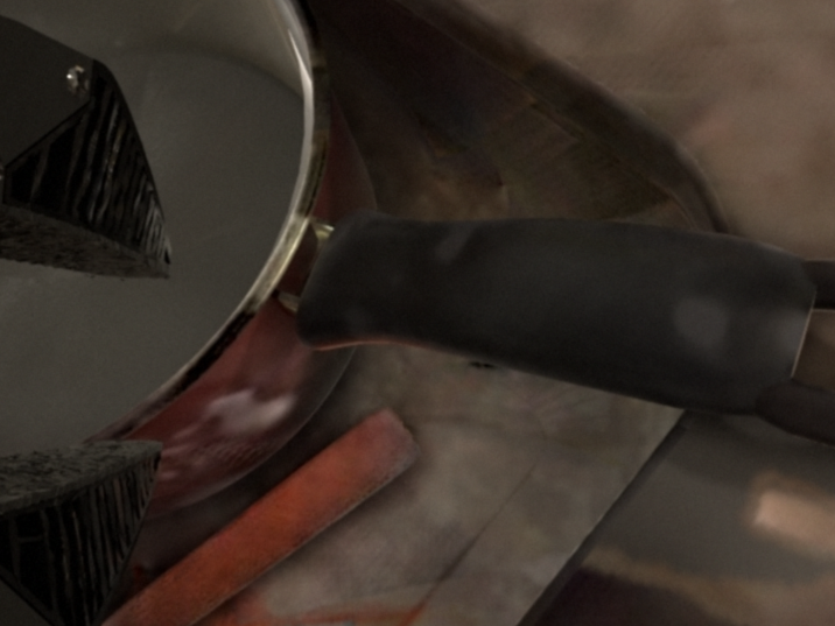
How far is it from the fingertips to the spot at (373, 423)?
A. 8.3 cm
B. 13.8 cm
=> B. 13.8 cm
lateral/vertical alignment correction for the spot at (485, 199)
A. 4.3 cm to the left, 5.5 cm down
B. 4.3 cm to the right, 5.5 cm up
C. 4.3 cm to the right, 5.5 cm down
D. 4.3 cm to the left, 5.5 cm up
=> B. 4.3 cm to the right, 5.5 cm up
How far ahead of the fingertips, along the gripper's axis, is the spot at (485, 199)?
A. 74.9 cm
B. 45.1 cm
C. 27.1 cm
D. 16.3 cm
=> D. 16.3 cm
